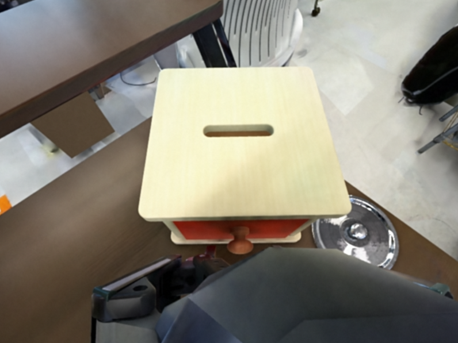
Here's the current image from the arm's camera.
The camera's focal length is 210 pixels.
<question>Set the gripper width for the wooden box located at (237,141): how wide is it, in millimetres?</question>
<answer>Maybe 147 mm.</answer>
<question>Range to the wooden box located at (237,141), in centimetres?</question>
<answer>Roughly 16.6 cm from the viewpoint.</answer>
